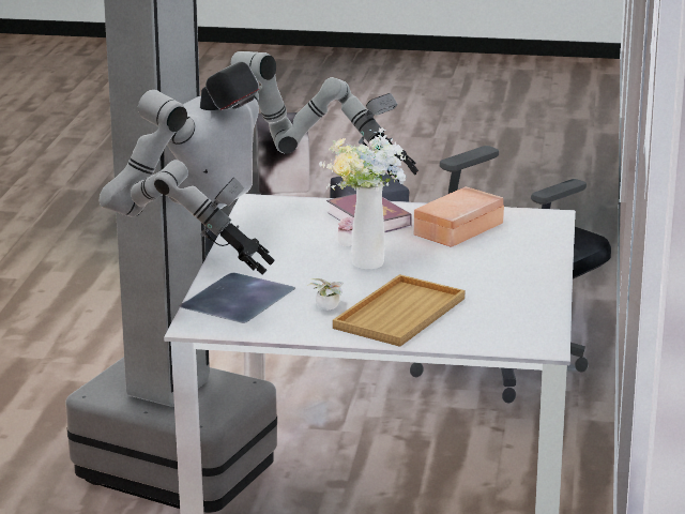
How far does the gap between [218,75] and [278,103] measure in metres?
0.388

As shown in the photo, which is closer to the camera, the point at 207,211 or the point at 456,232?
the point at 207,211

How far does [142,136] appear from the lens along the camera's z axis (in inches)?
177.38

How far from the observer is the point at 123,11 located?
4602 millimetres

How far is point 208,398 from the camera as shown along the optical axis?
5.089 m

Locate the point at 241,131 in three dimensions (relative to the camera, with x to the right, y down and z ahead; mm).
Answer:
(-275, -342, 4726)

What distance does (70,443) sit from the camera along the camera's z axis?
16.864 feet

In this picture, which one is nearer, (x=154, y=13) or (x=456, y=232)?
(x=154, y=13)

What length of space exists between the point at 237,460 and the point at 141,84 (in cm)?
113.5

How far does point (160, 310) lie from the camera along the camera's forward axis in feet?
16.094

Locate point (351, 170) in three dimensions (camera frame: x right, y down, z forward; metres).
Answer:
(0.024, -0.232, 4.678)

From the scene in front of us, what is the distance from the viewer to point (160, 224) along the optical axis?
15.740 feet

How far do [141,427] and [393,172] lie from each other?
1061 millimetres

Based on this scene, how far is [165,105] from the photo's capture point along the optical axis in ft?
14.654

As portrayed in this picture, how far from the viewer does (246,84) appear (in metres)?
4.625

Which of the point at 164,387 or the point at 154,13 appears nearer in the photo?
the point at 154,13

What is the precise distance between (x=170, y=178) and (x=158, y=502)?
118.6cm
